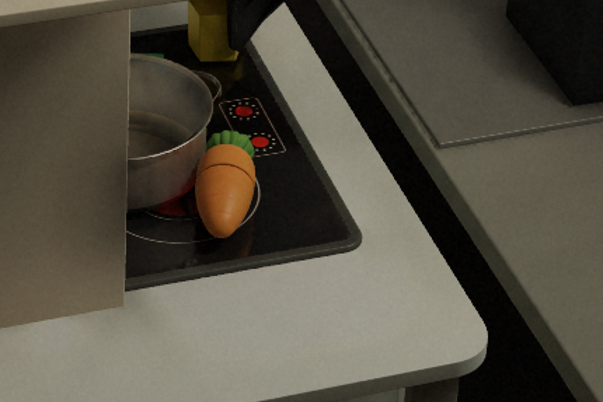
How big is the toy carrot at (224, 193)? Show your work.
True span ≈ 4.8 cm
Opposite edges: (224, 165), (224, 238)
Span in the image = 238 - 165 = 73 px
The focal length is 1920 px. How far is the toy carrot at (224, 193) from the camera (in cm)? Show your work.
Distance = focal length · true span / span in the image = 1920 · 4.8 / 73 = 126.2 cm
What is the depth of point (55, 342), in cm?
114.1
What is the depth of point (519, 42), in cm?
163.9
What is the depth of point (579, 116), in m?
1.545
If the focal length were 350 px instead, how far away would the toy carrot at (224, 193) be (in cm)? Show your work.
Distance = focal length · true span / span in the image = 350 · 4.8 / 73 = 23.0 cm
